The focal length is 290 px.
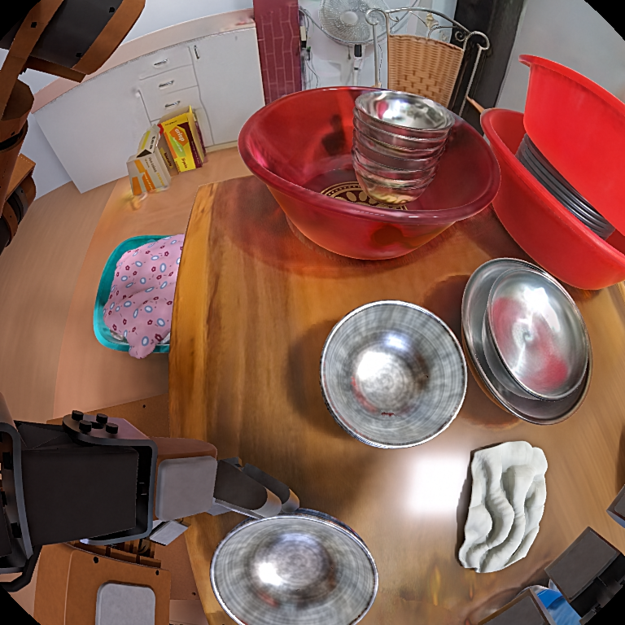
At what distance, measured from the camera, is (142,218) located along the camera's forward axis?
145.8 cm

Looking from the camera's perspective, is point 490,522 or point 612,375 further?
point 612,375

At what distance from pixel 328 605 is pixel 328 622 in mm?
17

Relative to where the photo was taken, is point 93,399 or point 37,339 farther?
point 37,339

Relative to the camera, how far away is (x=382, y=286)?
323mm

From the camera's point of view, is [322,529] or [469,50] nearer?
[322,529]

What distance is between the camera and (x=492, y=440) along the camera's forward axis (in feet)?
0.78

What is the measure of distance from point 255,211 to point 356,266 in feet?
0.56

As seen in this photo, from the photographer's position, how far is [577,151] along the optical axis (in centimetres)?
19.0

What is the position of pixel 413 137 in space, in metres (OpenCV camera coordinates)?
(0.109, -0.190, 0.257)

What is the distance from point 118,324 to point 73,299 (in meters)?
0.95

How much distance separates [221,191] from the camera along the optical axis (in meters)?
0.41

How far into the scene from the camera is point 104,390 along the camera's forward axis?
986 millimetres

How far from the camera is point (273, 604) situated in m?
0.14

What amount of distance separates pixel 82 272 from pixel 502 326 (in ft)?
6.21

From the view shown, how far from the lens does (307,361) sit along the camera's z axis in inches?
11.18

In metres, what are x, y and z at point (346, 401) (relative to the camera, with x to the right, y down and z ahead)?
(0.028, 0.074, 0.227)
